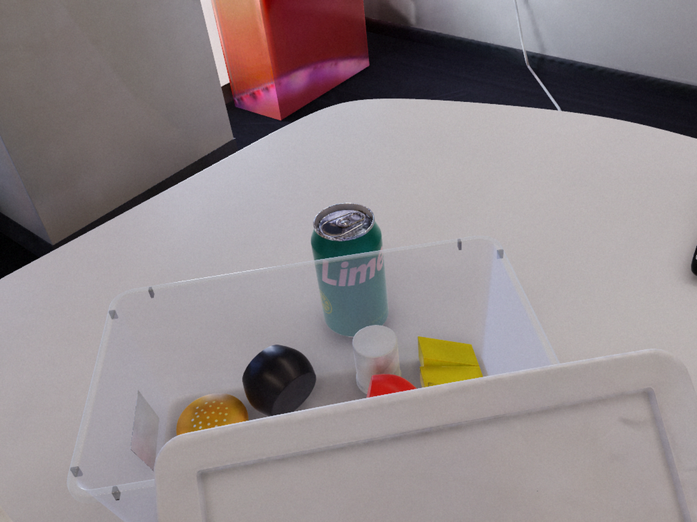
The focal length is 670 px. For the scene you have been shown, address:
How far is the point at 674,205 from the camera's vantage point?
2.467 feet

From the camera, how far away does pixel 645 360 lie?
1.362ft

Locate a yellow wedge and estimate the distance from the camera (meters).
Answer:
(437,348), 0.589 meters

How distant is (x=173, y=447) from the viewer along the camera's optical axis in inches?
15.85

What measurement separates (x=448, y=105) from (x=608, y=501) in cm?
70.7

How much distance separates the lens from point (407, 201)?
0.814 meters

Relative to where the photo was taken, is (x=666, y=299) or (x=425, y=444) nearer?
(x=425, y=444)

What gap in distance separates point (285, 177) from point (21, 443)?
0.452 metres

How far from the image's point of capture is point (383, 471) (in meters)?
0.404

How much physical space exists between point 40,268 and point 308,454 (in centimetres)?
51.9

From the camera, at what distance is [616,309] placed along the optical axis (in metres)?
0.637

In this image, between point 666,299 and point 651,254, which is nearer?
point 666,299

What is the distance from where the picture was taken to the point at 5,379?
0.650 meters

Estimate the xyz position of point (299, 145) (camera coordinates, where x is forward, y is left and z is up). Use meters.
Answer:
(0.950, 0.069, 0.164)

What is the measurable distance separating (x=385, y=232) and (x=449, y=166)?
15.7 centimetres

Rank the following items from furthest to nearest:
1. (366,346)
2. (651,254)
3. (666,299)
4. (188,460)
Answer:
(651,254)
(666,299)
(366,346)
(188,460)

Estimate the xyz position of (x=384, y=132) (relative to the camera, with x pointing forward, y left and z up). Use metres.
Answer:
(0.954, -0.051, 0.183)

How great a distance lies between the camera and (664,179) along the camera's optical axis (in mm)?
793
